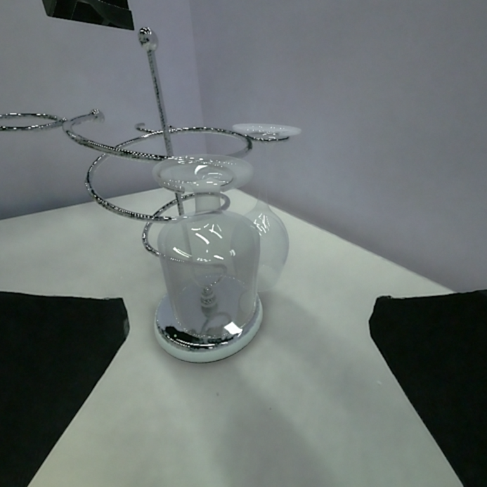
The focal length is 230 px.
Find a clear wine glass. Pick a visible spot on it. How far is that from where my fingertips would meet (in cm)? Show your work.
Where the fingertips would meet: at (249, 298), depth ~ 7.8 cm
Clear wine glass: at (217, 293), depth ~ 14.4 cm
Forward = object depth - fingertip depth = 14.4 - 7.8 = 6.6 cm
Right of the fingertips ~ -2.2 cm
Down from the fingertips ~ 1.3 cm
Total distance = sqrt(forward**2 + right**2 + down**2) = sqrt(6.6**2 + (-2.2)**2 + 1.3**2) = 7.1 cm
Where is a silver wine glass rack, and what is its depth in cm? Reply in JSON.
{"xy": [96, 116], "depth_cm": 21.2}
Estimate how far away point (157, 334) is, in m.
0.30
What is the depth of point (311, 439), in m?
0.22
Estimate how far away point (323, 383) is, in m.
0.26
